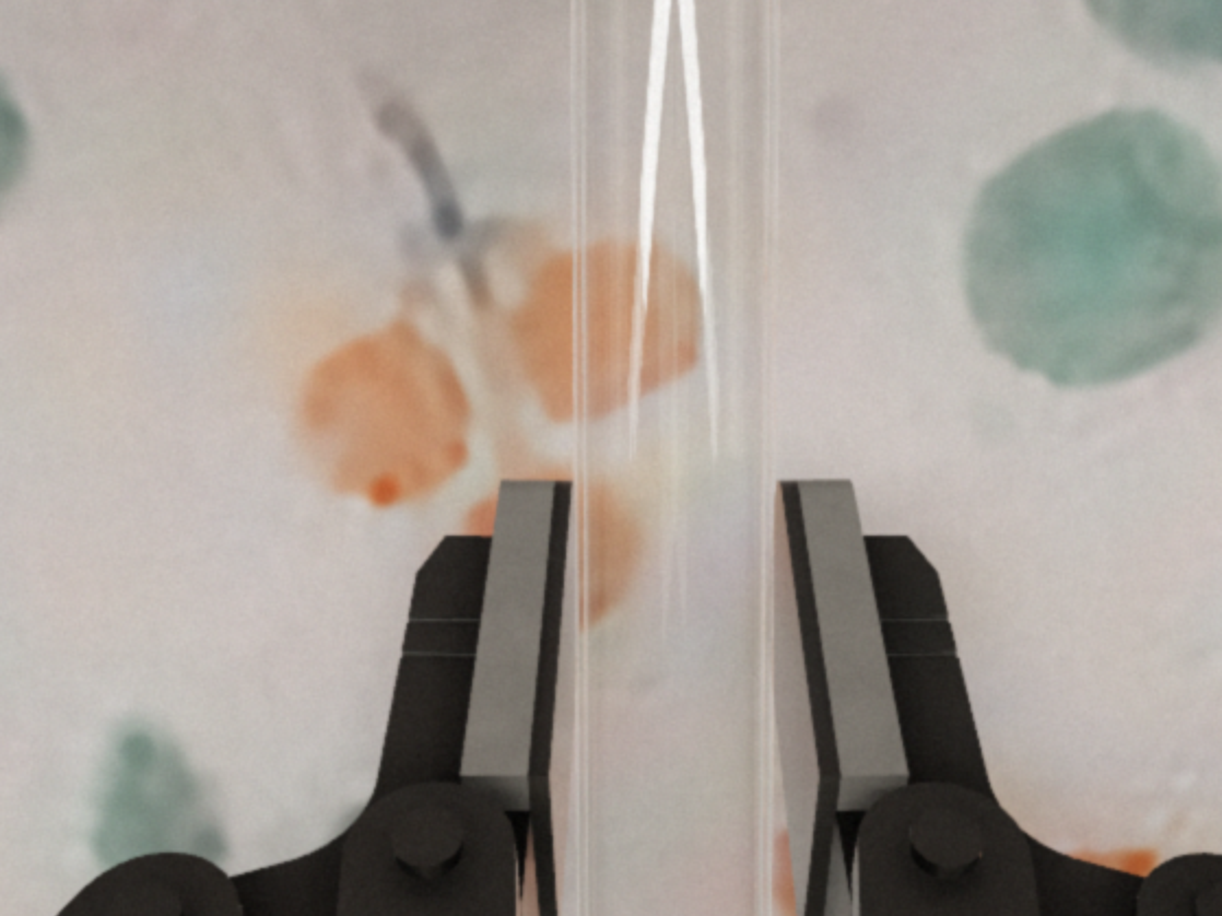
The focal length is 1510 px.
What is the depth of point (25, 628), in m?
0.175
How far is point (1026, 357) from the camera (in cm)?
17.4
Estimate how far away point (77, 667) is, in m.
0.176
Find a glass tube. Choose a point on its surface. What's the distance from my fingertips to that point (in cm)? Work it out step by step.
Where the fingertips would meet: pixel (675, 601), depth ≈ 14.2 cm
Glass tube: pixel (680, 329), depth ≈ 13.5 cm
Forward = object depth - fingertip depth = 13.5 - 14.2 = -0.7 cm
Right of the fingertips ≈ 0.0 cm
Down from the fingertips ≈ -2.5 cm
Total distance = √(forward² + right² + down²) = √((-0.7)² + 0.0² + (-2.5)²) = 2.6 cm
